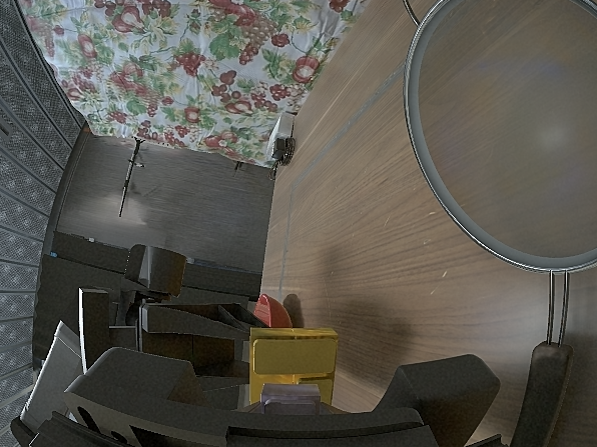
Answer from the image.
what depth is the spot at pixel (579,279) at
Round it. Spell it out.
Eight centimetres
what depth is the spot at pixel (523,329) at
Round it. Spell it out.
Eleven centimetres
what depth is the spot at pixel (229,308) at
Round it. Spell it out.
Twenty-five centimetres
